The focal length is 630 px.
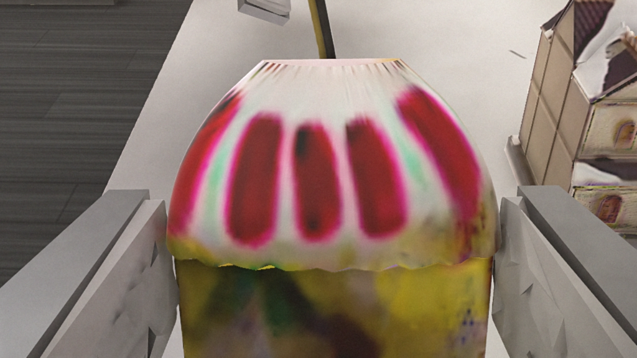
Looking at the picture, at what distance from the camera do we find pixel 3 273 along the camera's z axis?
4.482ft

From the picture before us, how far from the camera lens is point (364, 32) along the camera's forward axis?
57.5 cm

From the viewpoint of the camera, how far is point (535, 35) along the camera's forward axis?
0.57m

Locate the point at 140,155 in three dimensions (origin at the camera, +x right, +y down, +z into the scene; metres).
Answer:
(-0.121, -0.016, 0.430)

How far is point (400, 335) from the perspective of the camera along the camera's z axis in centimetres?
7.1

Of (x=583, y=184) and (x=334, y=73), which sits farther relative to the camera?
(x=583, y=184)

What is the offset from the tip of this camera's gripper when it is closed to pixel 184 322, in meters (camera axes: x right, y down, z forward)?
(-0.017, 0.007, 0.001)

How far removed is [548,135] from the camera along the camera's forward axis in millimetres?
359

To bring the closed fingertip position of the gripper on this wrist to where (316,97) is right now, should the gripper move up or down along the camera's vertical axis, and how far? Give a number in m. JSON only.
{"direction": "up", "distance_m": 0.016}

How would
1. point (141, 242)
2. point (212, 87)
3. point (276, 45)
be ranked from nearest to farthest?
point (141, 242)
point (212, 87)
point (276, 45)

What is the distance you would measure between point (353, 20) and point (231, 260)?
1.832 ft

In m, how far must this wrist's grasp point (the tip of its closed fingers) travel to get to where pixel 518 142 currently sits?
0.37

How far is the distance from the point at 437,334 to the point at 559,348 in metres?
0.02

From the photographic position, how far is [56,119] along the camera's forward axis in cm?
184.7

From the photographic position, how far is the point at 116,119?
1846 mm

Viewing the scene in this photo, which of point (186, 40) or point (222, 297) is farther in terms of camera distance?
point (186, 40)

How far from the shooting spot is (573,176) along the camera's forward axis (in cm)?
32.4

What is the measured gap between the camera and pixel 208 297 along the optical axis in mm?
70

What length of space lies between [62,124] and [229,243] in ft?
6.29

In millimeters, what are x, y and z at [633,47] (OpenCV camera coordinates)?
(150, -63, 302)

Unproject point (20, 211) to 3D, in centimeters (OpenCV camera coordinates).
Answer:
(-71.9, 7.9, 152.5)

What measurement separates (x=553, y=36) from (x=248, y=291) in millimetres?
327

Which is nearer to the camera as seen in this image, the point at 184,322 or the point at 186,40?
the point at 184,322

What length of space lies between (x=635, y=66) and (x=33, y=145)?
1.73m

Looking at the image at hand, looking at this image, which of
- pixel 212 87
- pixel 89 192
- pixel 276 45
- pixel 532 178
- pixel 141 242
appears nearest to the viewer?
pixel 141 242

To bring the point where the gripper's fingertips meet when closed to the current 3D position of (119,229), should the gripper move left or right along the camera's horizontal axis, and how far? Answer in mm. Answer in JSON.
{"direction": "left", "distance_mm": 20}

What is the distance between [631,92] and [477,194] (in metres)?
0.28
